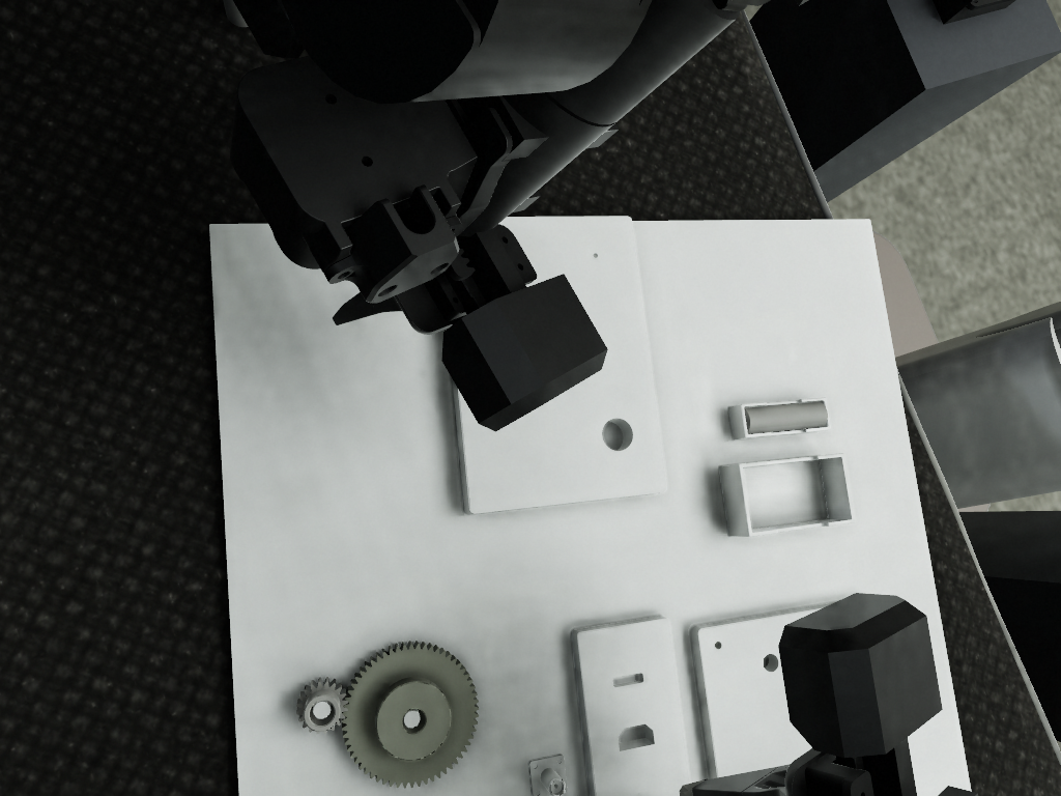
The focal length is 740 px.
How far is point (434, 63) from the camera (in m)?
0.135
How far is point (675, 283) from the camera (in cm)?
41.9
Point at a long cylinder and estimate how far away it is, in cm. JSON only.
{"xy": [780, 421], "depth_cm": 40.6}
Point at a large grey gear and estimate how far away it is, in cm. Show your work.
Pixel: (449, 701)
Edge pixels: (344, 705), (477, 724)
Span in pixels = sqrt((477 - 344)**2 + (724 - 705)**2) = 134 px
Physical span ~ 6.2 cm
Distance = focal length * physical span / span in pixels = 740 * 6.2 / 134 = 34.2 cm
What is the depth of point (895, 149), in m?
0.664
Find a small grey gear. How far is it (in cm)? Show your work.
Pixel: (316, 692)
Edge pixels: (322, 679), (322, 731)
Span in pixels = 731 - 679 = 52 px
Physical span ~ 2.4 cm
Distance = focal length * physical span / span in pixels = 740 * 2.4 / 52 = 34.2 cm
